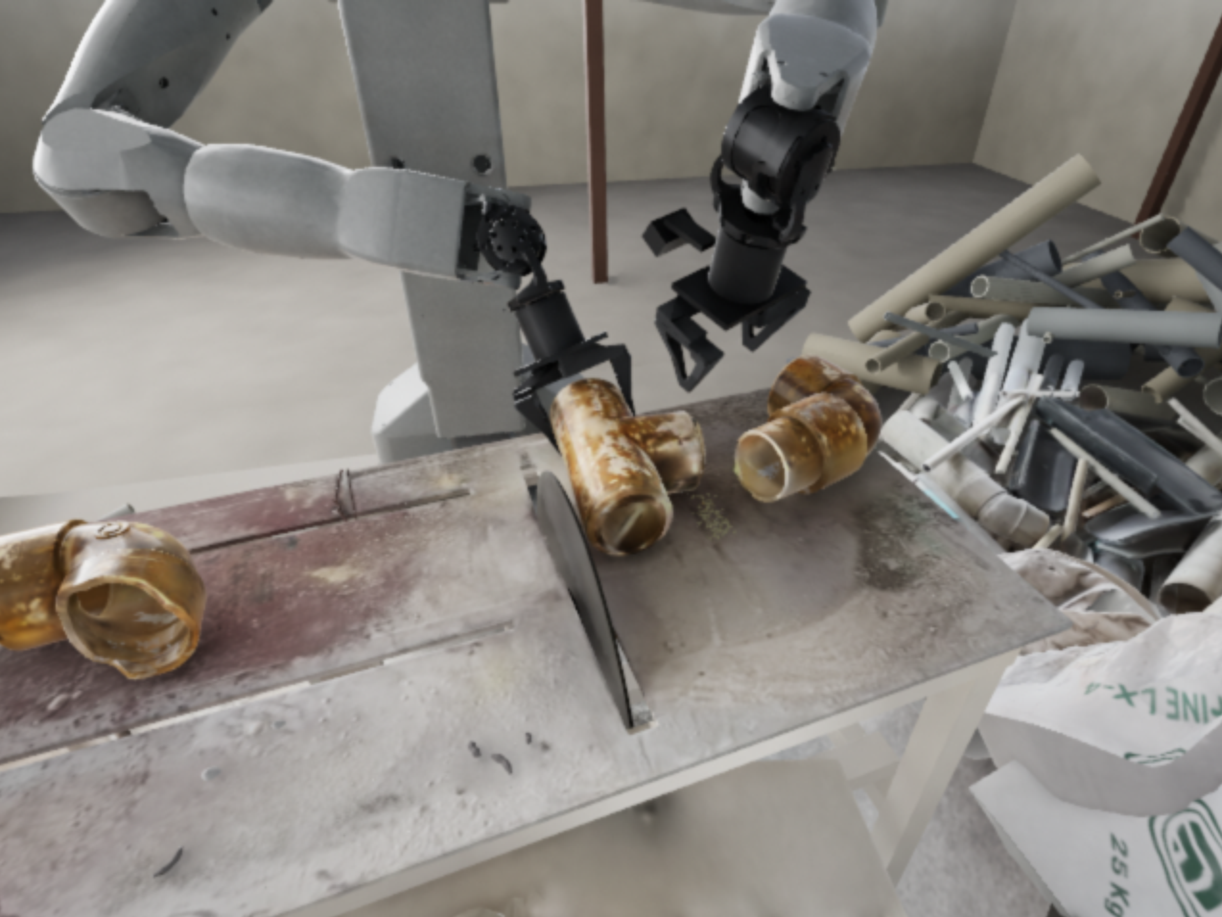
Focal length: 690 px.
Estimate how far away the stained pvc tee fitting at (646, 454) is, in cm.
67.5
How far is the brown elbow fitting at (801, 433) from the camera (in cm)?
70.3
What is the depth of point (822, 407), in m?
0.696
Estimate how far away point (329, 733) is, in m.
0.501
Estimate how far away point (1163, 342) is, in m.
1.859
